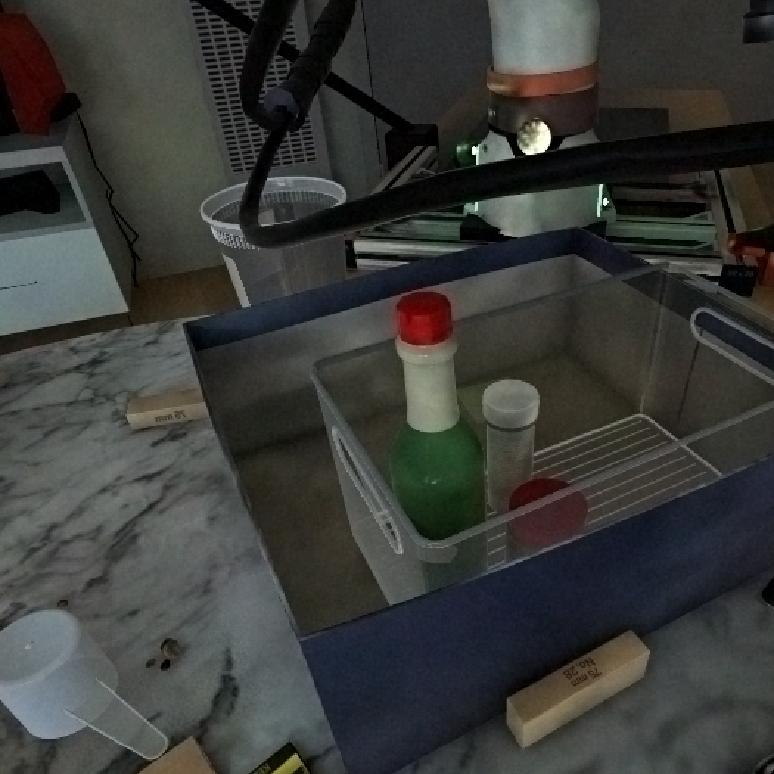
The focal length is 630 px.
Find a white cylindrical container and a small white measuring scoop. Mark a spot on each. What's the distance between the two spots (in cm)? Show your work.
White cylindrical container: at (513, 472), depth: about 39.2 cm
Small white measuring scoop: at (59, 690), depth: about 30.1 cm
Difference across the image: about 24.3 cm
Depth difference = 39.2 - 30.1 = 9.1 cm
Total distance = sqrt(difference across the image^2 + depth difference^2) = sqrt(24.3^2 + 9.1^2) = 25.9 cm
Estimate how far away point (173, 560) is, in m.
0.404
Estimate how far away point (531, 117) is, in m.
0.664
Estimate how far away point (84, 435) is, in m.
0.508
